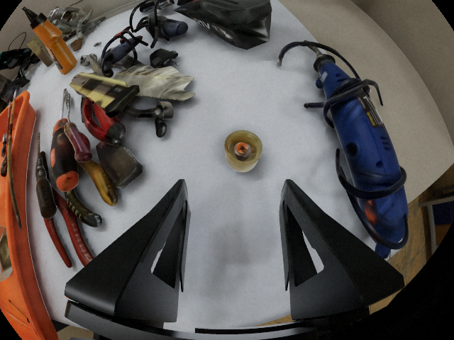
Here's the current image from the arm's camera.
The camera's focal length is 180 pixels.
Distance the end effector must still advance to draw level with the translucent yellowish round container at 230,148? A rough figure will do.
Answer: Around 6 centimetres to go.
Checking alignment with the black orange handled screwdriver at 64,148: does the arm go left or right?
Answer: For the black orange handled screwdriver at 64,148, it's left.
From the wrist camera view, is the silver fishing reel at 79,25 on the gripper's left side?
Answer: Yes.
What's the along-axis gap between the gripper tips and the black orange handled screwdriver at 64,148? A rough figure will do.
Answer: Something like 4 centimetres.
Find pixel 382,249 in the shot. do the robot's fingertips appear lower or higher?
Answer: In the shot, the robot's fingertips appear higher than pixel 382,249.
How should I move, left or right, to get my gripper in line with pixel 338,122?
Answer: That's right.
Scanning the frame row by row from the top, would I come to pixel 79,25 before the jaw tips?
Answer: Yes.
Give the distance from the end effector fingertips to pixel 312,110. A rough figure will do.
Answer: Pixel 312,110 is 13 centimetres away.
